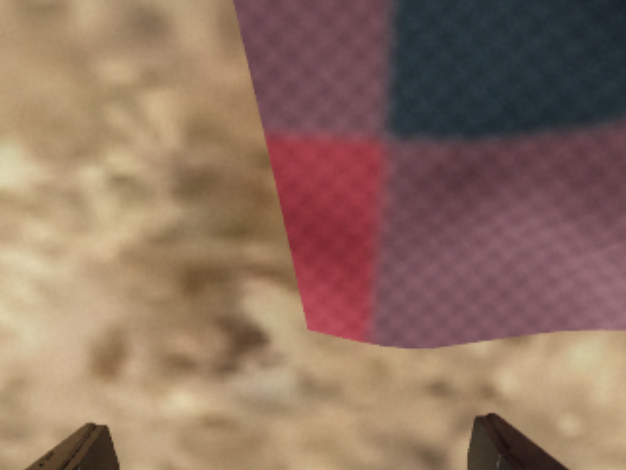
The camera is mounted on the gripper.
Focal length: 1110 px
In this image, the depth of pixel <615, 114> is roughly 6 inches.
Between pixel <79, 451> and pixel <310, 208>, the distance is 2 inches.
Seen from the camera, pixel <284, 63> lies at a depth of 6 inches.
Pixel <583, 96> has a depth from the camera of 6 inches.
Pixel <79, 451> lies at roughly 5 inches from the camera.
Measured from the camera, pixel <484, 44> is 6 inches away.
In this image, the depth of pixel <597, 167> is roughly 6 inches.
